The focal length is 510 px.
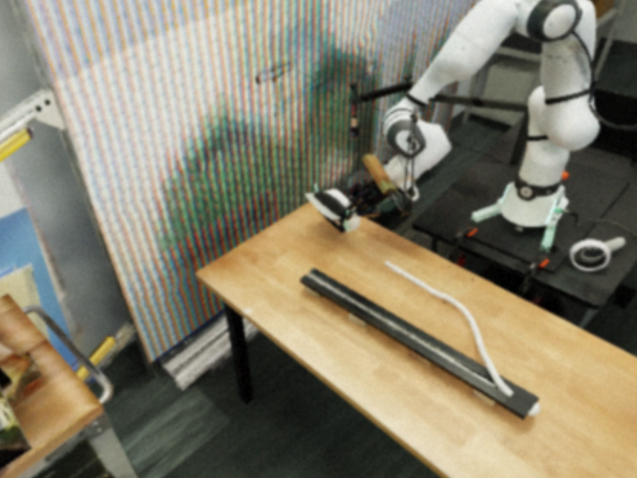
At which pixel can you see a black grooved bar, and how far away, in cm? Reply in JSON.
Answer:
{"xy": [490, 396], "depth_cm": 124.3}

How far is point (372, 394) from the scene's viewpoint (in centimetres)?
129.3

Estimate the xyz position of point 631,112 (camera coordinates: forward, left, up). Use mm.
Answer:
(2029, -1056, 422)

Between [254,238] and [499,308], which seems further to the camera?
[254,238]

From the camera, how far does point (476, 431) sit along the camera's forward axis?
4.028 ft

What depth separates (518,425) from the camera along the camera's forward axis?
124.6 cm

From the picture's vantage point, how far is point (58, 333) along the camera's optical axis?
3.935 feet

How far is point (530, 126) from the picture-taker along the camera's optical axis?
5.367ft

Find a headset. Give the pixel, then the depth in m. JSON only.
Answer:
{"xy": [328, 202], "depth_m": 1.679}

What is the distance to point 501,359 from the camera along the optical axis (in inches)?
54.88

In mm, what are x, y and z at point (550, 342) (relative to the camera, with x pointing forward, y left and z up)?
(1442, -596, -279)

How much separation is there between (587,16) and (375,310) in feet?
2.784

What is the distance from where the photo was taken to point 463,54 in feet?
4.430

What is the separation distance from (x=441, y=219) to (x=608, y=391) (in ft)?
2.392

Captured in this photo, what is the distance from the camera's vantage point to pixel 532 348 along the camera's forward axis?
1425mm

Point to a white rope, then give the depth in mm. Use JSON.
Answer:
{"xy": [432, 291], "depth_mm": 1563}

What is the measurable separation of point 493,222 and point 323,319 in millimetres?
702

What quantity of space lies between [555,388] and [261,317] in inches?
30.10

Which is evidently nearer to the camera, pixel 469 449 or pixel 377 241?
pixel 469 449

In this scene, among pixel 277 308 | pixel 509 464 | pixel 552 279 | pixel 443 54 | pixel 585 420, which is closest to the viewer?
pixel 509 464
